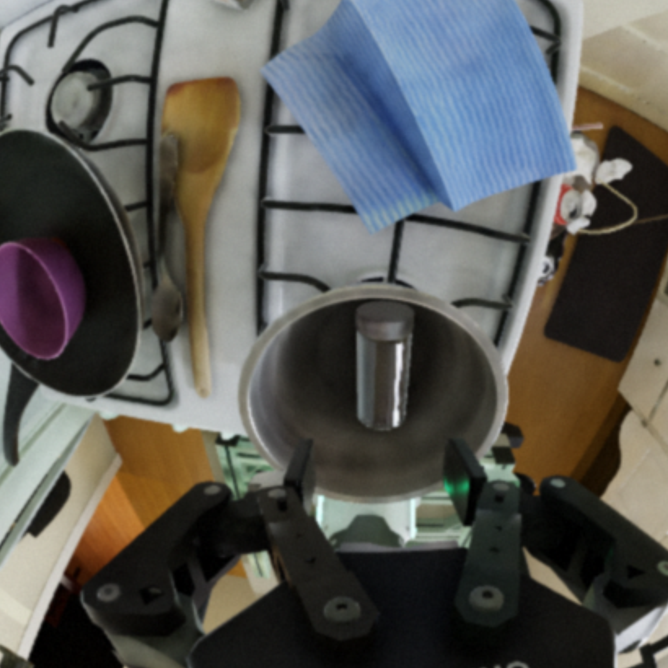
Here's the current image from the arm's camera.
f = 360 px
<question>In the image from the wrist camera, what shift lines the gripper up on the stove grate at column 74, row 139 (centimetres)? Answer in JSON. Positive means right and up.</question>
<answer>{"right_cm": -25.3, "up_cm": 21.9}</answer>
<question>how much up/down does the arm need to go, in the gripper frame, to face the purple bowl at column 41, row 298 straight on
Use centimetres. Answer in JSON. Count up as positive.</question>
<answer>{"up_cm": 8.1}</answer>
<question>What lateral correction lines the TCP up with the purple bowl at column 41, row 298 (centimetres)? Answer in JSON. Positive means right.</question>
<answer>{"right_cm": -34.0}</answer>
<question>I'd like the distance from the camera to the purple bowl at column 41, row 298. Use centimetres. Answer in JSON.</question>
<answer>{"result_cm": 27.7}</answer>
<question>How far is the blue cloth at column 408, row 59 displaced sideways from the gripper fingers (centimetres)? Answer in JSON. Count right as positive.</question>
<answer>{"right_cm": 2.0}</answer>
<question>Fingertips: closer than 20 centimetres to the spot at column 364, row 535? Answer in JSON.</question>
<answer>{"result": false}</answer>
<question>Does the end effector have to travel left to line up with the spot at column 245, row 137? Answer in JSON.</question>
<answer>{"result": true}</answer>
